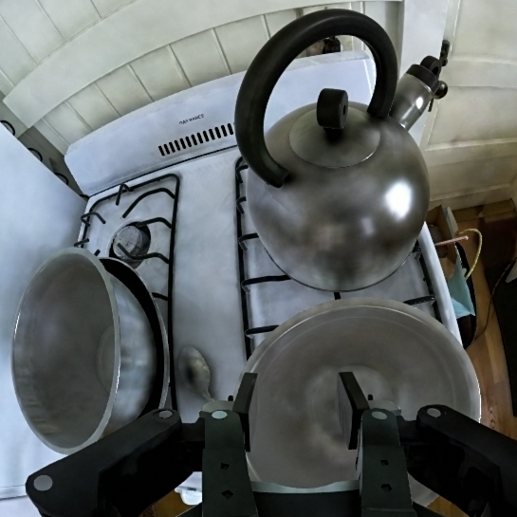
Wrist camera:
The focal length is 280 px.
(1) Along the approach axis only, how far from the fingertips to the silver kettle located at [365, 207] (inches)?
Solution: 2.7 inches
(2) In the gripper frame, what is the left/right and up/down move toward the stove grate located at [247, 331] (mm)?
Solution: 51 millimetres to the left, then 24 millimetres down
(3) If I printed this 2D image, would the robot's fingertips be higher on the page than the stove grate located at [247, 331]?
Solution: No
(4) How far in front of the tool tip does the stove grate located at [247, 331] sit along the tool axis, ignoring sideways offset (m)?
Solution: 0.162 metres
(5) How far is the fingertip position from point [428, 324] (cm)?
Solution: 10.5 centimetres
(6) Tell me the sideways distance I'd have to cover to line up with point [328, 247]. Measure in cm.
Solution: 2.5 centimetres to the right
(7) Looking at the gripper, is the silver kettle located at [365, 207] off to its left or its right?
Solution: Right
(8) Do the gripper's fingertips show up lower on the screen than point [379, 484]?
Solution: No
